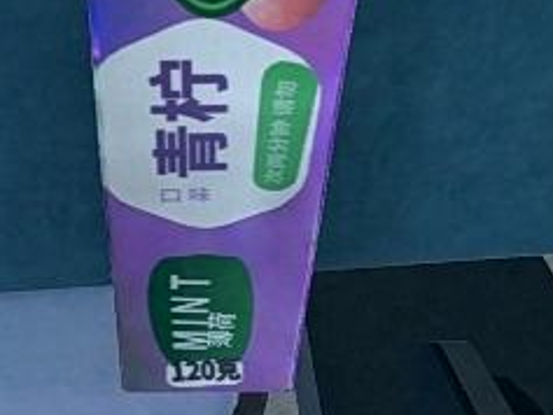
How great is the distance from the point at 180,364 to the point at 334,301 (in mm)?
193

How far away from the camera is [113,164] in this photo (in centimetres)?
15.6

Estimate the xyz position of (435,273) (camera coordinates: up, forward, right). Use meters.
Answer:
(-0.035, 0.411, 0.087)

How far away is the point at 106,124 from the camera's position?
5.81 inches

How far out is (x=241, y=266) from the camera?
18.5 centimetres

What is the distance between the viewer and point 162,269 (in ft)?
0.598

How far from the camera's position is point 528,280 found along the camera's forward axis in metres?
0.409

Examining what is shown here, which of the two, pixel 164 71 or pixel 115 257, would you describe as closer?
pixel 164 71

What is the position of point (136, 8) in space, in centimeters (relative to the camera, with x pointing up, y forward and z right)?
(4.0, 12.8, -2.8)

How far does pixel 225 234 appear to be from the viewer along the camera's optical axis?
175 mm

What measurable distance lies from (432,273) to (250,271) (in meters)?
0.244

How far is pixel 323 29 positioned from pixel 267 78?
0.016 m

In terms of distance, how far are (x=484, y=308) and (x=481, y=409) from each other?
301 millimetres

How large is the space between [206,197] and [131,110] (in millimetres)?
31

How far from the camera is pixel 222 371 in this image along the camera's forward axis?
217 millimetres

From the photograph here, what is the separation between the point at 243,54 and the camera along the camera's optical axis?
0.139 meters

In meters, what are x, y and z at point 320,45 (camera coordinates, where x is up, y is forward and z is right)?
(0.034, 0.139, 0.009)

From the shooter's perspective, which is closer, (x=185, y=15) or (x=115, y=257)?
(x=185, y=15)

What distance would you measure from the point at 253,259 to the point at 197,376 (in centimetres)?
5.5

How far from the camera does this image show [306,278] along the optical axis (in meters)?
0.190
